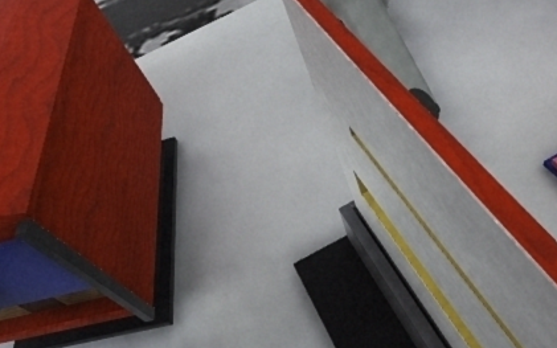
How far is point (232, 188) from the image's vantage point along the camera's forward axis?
1.281 feet

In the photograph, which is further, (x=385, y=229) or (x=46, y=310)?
(x=46, y=310)

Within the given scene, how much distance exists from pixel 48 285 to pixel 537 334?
0.742 ft

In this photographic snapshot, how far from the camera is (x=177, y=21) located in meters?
1.96

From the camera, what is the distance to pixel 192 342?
0.32 meters

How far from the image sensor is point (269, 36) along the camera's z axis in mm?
491

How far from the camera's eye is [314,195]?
36.6 centimetres

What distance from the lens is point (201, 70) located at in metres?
0.49

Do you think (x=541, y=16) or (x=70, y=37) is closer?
(x=70, y=37)

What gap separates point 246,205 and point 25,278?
0.18 meters

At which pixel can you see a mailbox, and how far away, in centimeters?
[40, 176], 21.4 centimeters

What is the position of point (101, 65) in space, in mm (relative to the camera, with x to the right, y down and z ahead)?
(-118, -72, 310)

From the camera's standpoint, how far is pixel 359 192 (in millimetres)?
243

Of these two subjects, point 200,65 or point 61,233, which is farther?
point 200,65

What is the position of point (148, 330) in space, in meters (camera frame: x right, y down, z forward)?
(-0.093, 0.112, 0.338)

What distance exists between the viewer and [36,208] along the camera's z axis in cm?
21.2

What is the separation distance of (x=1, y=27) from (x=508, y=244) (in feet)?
0.99

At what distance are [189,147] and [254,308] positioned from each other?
170 mm
